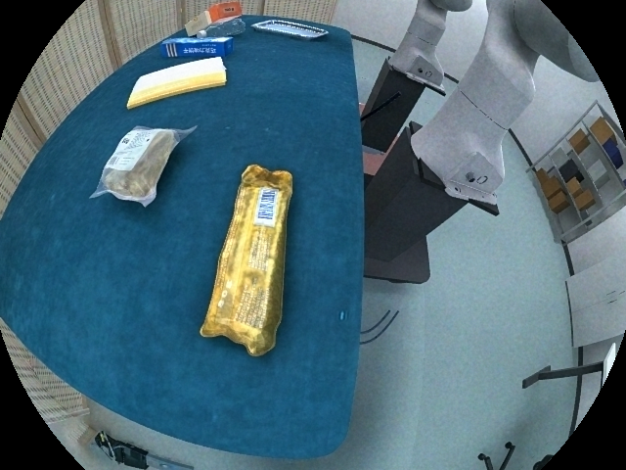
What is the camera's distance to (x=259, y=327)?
0.559ft

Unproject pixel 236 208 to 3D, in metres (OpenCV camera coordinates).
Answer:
(-0.076, -0.027, 0.213)

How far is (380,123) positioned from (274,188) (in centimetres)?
72.0

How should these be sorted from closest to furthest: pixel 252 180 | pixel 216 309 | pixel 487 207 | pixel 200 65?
pixel 216 309 < pixel 252 180 < pixel 487 207 < pixel 200 65

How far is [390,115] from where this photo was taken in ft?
2.372

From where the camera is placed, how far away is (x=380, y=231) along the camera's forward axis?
20.19 inches

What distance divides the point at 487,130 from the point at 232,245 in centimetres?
37.0

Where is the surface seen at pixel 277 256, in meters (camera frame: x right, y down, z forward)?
(-0.032, 0.019, 0.200)

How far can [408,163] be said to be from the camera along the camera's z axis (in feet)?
1.194

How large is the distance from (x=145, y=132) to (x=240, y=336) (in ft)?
0.884

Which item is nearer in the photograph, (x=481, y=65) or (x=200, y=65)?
(x=481, y=65)

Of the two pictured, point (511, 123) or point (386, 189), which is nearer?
point (511, 123)

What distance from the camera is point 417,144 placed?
0.346 metres

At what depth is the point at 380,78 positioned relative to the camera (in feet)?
2.146

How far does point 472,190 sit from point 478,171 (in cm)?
4.8

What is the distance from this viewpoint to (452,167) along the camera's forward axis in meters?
0.303

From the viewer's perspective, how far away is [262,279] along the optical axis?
0.189 meters
